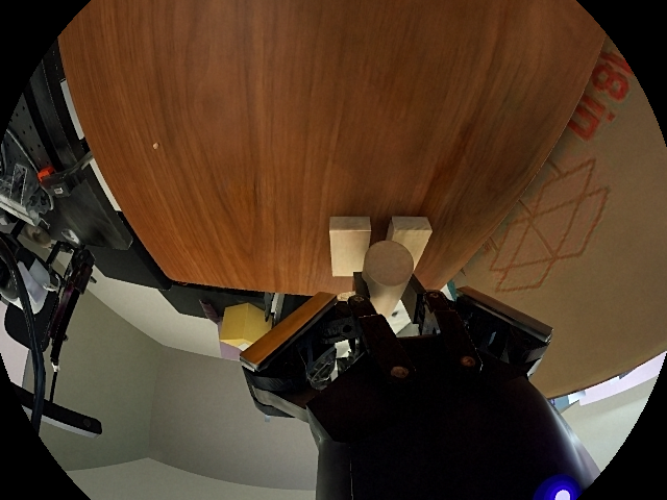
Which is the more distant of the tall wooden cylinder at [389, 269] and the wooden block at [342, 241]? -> the wooden block
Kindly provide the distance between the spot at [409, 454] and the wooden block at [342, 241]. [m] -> 0.145 m
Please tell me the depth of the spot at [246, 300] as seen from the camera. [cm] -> 108.8 cm
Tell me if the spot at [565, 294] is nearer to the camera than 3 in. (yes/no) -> no
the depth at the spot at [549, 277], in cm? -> 14.3 cm
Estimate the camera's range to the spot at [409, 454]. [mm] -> 31 mm
